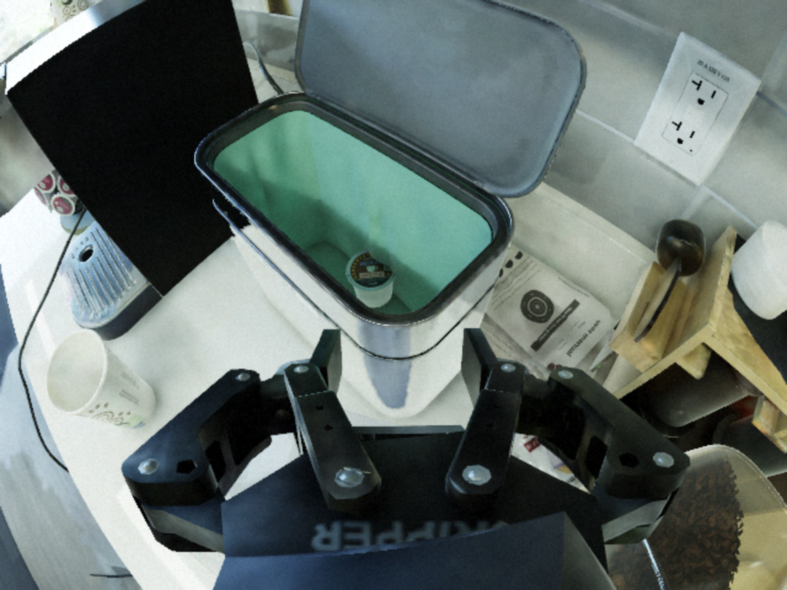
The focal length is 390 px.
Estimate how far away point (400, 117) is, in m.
0.25
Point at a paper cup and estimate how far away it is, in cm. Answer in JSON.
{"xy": [71, 365], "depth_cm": 30.9}
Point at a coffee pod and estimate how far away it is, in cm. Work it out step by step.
Location: (370, 288)
Edges: (350, 259), (389, 298)
Span in pixels = √((389 - 350)² + (298 - 259)²) = 55 px
Real span ≈ 5.7 cm
Depth = focal length · real span / span in pixels = 390 · 5.7 / 55 = 40.4 cm
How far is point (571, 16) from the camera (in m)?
0.24
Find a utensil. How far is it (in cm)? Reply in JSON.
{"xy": [672, 278], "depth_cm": 24.2}
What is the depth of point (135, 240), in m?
0.37
